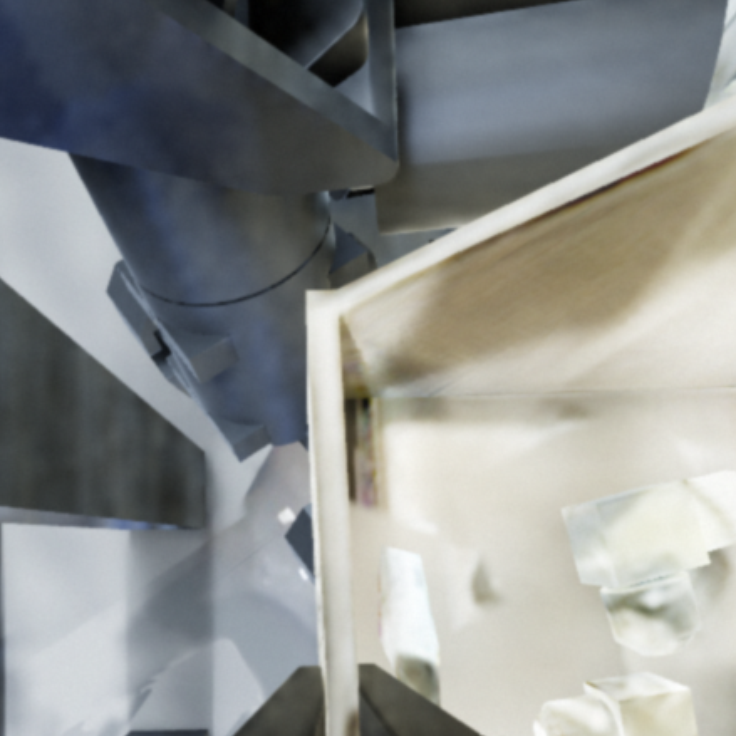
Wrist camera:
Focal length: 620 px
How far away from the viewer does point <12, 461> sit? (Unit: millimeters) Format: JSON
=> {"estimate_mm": 366}
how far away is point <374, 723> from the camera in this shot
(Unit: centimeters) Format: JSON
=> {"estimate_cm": 7.4}
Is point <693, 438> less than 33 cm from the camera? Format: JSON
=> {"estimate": true}
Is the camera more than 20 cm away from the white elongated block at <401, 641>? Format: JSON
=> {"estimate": false}
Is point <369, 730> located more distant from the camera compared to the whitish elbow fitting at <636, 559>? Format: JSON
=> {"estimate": false}
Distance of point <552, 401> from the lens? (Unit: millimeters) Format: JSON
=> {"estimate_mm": 161}
